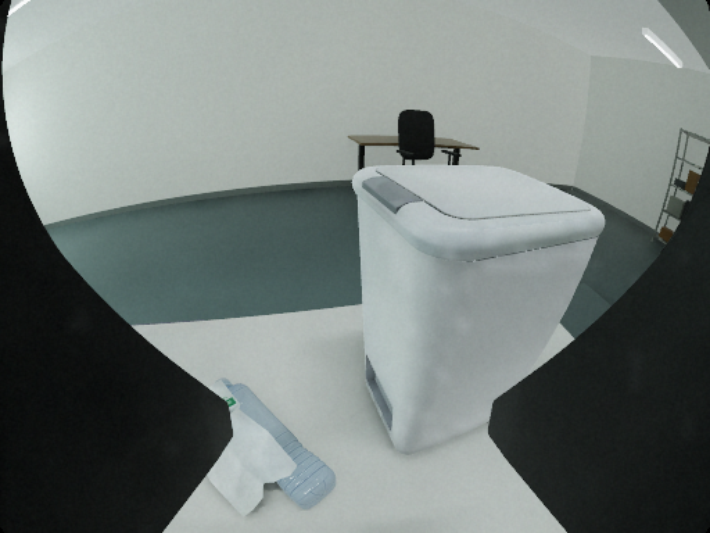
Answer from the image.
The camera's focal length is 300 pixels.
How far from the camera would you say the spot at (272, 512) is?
0.287 meters
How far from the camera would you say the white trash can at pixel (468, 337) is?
0.240 meters
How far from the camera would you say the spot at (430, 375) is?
0.259 meters
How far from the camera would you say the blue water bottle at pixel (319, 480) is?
0.291 meters
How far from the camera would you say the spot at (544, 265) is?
0.227 meters
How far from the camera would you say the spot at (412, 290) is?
0.227 meters
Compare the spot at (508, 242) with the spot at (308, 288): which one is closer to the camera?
The spot at (508, 242)
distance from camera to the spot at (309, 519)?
0.284 meters
